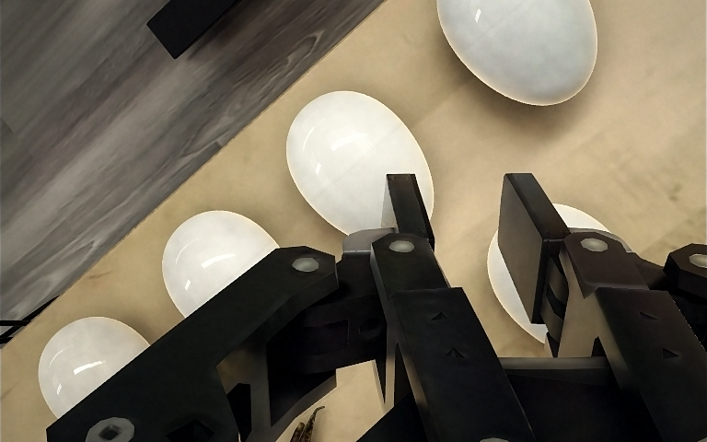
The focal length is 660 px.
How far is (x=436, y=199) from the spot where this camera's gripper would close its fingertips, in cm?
8.9

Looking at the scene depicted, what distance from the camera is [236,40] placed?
122.1cm

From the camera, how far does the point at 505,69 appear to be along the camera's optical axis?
21.1 cm

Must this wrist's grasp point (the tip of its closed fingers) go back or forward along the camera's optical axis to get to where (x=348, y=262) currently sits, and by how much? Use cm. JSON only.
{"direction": "back", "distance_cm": 4.1}

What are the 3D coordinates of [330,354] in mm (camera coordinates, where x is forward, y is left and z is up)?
(123, 4, -25)

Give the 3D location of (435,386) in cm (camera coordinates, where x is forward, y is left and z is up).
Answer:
(8.4, -1.0, -2.1)

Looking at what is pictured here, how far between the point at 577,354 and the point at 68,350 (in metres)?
0.212

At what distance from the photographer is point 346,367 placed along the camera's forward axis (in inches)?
11.00

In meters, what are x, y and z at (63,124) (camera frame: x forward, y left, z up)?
(1.319, 0.583, 0.193)

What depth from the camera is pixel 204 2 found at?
1.128 metres

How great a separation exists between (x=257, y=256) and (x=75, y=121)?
3.961 feet

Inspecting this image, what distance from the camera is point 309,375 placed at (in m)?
0.127

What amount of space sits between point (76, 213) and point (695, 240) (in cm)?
130.2

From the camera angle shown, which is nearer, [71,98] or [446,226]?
[446,226]

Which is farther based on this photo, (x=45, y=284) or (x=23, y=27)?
(x=45, y=284)

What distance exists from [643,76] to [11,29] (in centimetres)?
136.7

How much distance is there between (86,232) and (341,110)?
4.104 feet

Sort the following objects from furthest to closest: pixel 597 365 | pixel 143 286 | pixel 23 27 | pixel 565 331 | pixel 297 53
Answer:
pixel 23 27, pixel 297 53, pixel 143 286, pixel 565 331, pixel 597 365

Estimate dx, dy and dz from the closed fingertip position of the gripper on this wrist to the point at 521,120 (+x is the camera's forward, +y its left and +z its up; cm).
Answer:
(7.8, -3.7, 3.5)

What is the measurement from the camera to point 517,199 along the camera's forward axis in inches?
6.05

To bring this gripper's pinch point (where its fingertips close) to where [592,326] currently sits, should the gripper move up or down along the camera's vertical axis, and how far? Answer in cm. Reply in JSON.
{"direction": "down", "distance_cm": 2.0}

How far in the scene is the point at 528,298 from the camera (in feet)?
0.475

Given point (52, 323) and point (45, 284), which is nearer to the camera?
point (52, 323)

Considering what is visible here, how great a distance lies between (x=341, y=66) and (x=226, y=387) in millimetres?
183

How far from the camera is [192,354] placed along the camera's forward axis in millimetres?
96

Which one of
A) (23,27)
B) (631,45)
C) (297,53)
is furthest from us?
(23,27)

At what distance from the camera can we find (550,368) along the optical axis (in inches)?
3.87
